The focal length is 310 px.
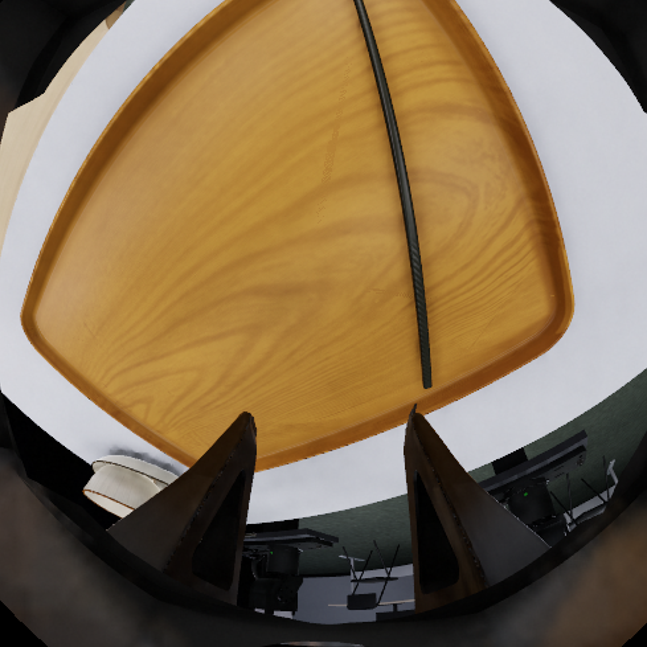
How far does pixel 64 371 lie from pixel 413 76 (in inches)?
13.29

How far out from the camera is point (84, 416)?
0.282m

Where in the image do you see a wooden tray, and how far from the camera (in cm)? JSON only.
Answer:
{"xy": [240, 197], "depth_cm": 13.4}

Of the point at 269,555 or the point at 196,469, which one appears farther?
the point at 269,555

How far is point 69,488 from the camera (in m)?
0.784

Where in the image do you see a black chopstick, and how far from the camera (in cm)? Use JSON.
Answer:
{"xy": [379, 77], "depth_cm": 9.4}

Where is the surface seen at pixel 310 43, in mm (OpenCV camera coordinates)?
(-7, -115, 90)

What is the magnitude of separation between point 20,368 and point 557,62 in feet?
1.789

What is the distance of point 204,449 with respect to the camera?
0.281 metres

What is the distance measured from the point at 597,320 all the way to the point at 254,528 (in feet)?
5.652

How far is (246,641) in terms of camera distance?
9 millimetres

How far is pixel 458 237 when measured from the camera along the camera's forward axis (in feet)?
0.466

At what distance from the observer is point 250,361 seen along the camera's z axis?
0.199m

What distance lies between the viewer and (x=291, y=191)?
0.132 m

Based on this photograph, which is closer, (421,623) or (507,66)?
(421,623)

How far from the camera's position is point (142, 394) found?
23.3 centimetres

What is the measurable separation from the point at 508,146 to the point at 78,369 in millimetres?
358

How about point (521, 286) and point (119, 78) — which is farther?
point (521, 286)

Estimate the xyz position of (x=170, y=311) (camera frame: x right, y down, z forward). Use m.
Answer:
(-0.096, -0.006, 0.177)
